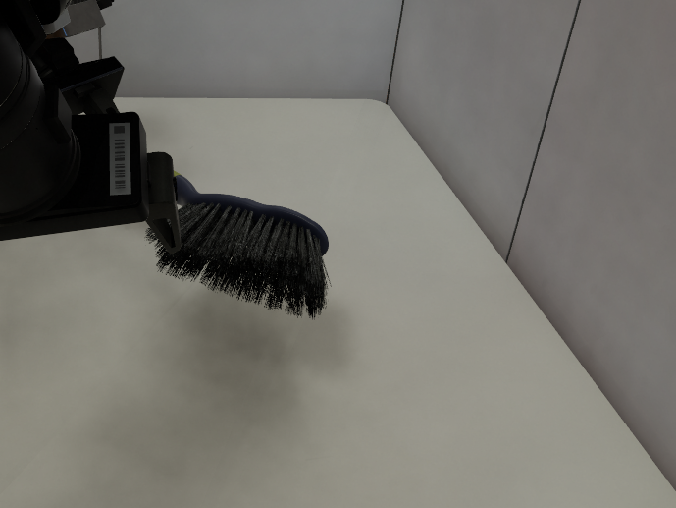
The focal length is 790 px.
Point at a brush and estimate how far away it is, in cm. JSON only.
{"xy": [278, 246], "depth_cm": 57.2}
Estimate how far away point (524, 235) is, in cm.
81.1
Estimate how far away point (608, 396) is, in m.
0.69
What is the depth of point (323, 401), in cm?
62.6
